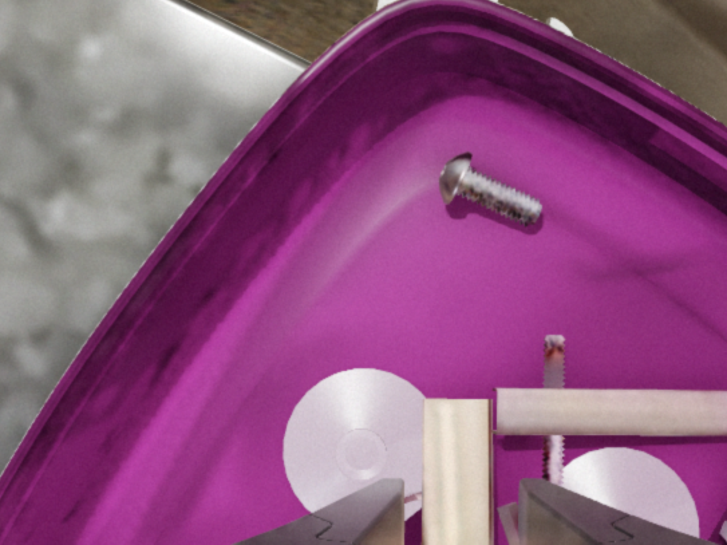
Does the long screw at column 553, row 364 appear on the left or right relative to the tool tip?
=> The long screw at column 553, row 364 is positioned to the gripper's right.
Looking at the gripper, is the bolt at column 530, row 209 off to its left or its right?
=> For alignment with the bolt at column 530, row 209, the direction of travel is right.
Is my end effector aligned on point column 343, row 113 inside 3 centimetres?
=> No.
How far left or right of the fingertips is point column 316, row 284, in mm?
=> Taken left-right from the claw, point column 316, row 284 is located 27 millimetres to the left.
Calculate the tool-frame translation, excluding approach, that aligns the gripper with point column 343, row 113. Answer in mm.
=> The in-plane displacement from the gripper axis to point column 343, row 113 amounts to 21 millimetres to the left and 66 millimetres up.
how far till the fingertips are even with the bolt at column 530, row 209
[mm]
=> Projected onto the approach axis, the distance from the fingertips to the bolt at column 530, row 209 comes to 20 millimetres.
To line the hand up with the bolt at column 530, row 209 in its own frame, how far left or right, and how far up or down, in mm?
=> The sideways and vertical offset from the gripper's axis to the bolt at column 530, row 209 is 13 millimetres to the right and 48 millimetres up.
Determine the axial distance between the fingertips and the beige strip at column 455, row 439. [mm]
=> The axial distance from the jaws to the beige strip at column 455, row 439 is 5 millimetres.
